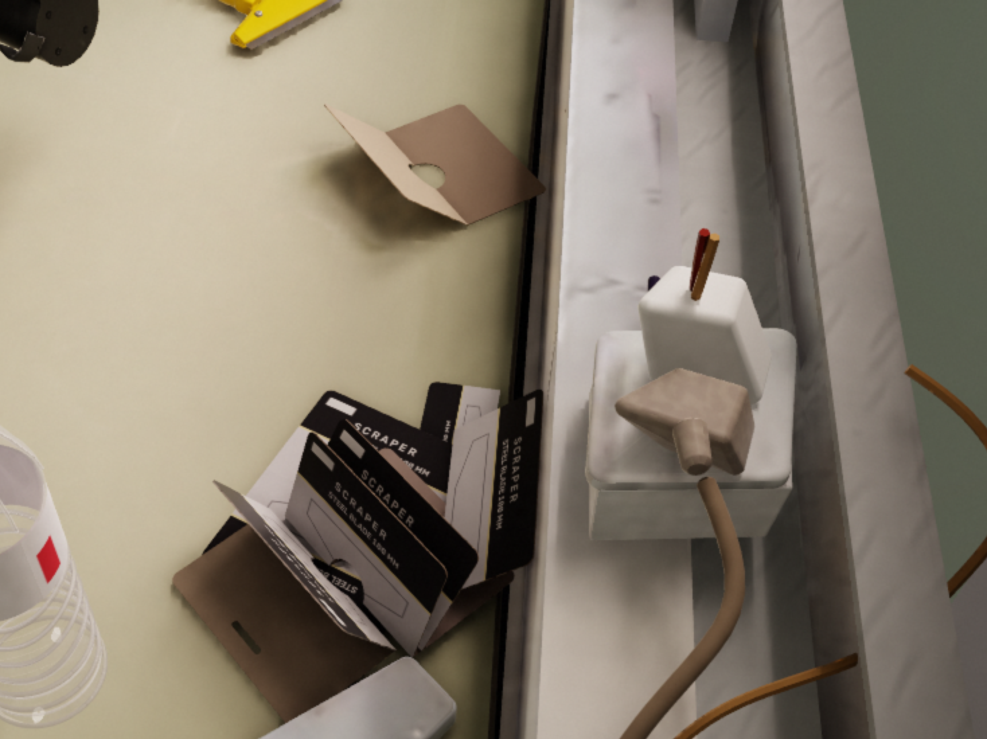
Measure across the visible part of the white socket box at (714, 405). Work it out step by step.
Physical size ≈ 8.6 cm
Edge pixels: (589, 401), (793, 408)
Size in the image = √((793 - 589)² + (408 - 401)²) = 204 px
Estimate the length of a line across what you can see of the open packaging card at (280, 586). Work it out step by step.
Physical size ≈ 6.9 cm
Edge pixels: (219, 641), (313, 557)
Size in the image = √((313 - 219)² + (641 - 557)²) = 126 px
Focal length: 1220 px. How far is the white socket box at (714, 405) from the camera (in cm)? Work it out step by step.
Depth = focal length × physical size / size in the image = 1220 × 8.6 / 204 = 51.4 cm
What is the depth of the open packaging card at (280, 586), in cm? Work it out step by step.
Depth = focal length × physical size / size in the image = 1220 × 6.9 / 126 = 66.8 cm
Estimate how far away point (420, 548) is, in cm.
60.9
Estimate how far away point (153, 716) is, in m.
0.624
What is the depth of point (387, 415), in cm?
73.4
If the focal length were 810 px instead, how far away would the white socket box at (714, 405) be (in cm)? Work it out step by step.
Depth = focal length × physical size / size in the image = 810 × 8.6 / 204 = 34.1 cm
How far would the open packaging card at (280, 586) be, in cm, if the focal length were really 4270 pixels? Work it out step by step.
Depth = focal length × physical size / size in the image = 4270 × 6.9 / 126 = 233.8 cm
